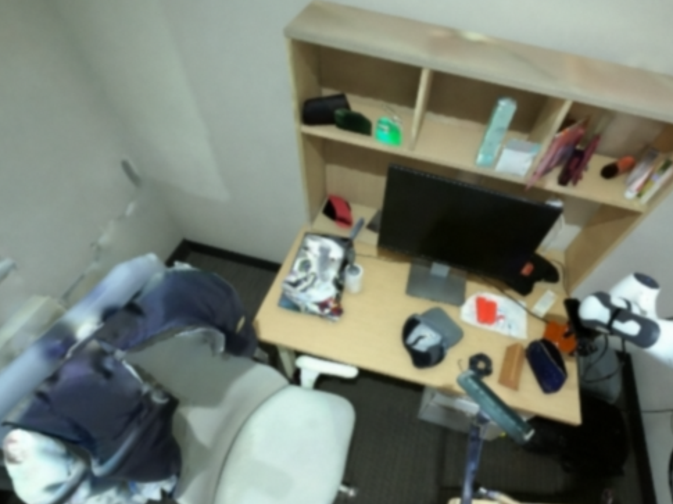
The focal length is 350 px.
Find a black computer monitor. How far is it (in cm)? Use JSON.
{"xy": [455, 239], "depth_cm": 120.4}
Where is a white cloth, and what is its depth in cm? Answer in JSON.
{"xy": [469, 317], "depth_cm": 139.1}
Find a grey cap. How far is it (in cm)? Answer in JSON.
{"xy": [425, 343], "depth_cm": 131.0}
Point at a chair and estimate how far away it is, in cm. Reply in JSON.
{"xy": [251, 492], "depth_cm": 124.7}
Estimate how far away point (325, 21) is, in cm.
97.9
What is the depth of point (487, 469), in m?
1.809
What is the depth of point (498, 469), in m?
1.815
